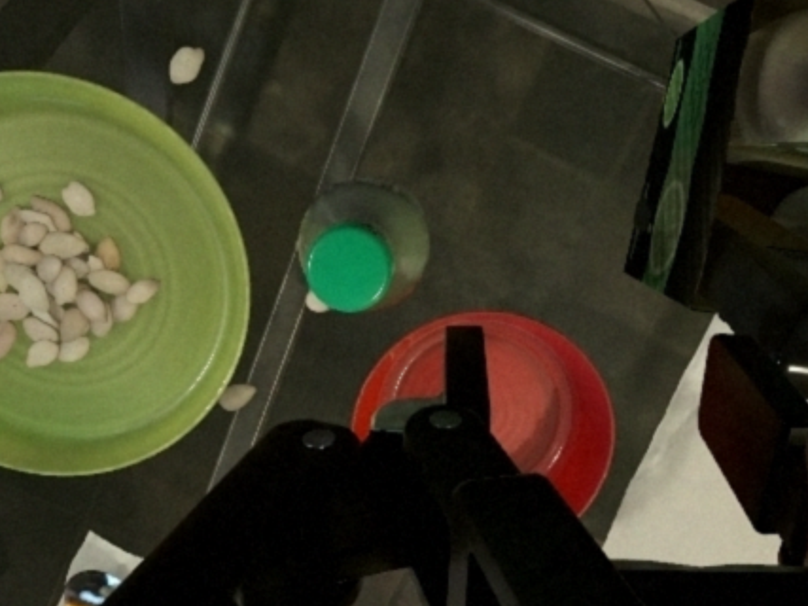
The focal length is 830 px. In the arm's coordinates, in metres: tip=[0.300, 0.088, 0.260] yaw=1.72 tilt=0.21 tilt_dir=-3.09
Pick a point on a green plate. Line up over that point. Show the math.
Green plate: at (135, 375)
Going straight down, the gripper lands at: (491, 248)
Gap right in the image ≈ -0.174 m
Gap up in the image ≈ -0.067 m
Image right, in the arm's axes = (cos(yaw), sin(yaw)) = (cos(1.72), sin(1.72)) = (-0.149, 0.989)
Image up, in the arm's axes = (-sin(yaw), cos(yaw)) = (-0.989, -0.149)
Move = gap right × image right + gap up × image up = -0.174 × (-0.149, 0.989) + (-0.067) × (-0.989, -0.149) = (0.092, -0.162) m
Target = tip + move = (0.300, 0.088) + (0.092, -0.162) = (0.392, -0.074) m
Distance to move = √(0.092² + (-0.162)²) = 0.186 m
Already lined up (within 0.02 m)? 0.186 ≥ 0.02, so no
